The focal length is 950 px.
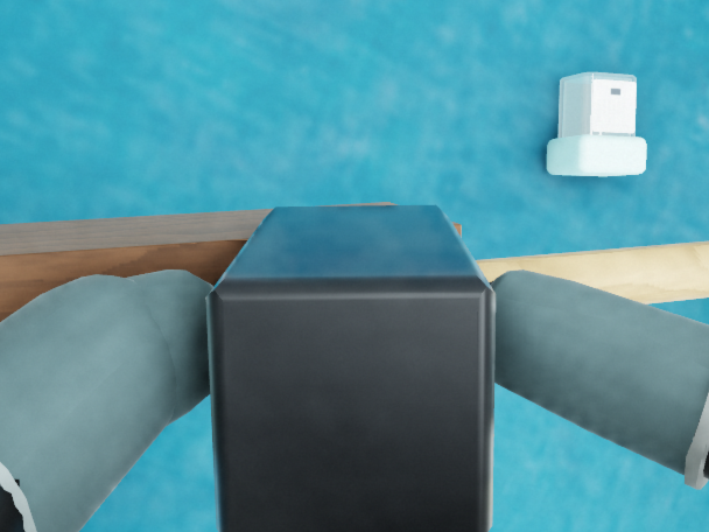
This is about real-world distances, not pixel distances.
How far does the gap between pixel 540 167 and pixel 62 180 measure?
0.150 meters

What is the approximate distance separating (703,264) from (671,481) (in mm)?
219

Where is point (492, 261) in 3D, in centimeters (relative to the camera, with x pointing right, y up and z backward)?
(2.1, 0.1, -14.8)

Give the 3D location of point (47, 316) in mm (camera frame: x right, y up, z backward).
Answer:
(-31, -5, -96)

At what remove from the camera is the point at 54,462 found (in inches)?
3.29

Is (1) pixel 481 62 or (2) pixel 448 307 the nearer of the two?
(2) pixel 448 307

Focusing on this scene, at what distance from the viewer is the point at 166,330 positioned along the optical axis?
0.103 m

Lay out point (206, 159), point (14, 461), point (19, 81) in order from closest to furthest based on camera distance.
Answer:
point (14, 461) → point (19, 81) → point (206, 159)

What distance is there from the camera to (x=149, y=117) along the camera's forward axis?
26.9 centimetres

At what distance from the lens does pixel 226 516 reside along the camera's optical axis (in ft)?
0.312

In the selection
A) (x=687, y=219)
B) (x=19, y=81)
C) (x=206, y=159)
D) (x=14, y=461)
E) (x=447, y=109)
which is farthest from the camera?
(x=687, y=219)

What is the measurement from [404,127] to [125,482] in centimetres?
13.6

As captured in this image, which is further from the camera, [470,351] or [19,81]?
[19,81]

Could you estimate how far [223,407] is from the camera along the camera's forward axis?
0.304 ft

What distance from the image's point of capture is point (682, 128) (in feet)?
1.084

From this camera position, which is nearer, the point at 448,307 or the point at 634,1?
the point at 448,307

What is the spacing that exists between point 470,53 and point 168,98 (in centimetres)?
9.6

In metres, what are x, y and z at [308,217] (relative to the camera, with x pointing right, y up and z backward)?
(-0.006, 0.007, -0.131)

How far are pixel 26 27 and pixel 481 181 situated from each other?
0.469ft

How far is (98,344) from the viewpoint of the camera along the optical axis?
0.310 feet

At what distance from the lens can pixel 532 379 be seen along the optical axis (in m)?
0.105

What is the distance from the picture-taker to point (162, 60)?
26.8 cm
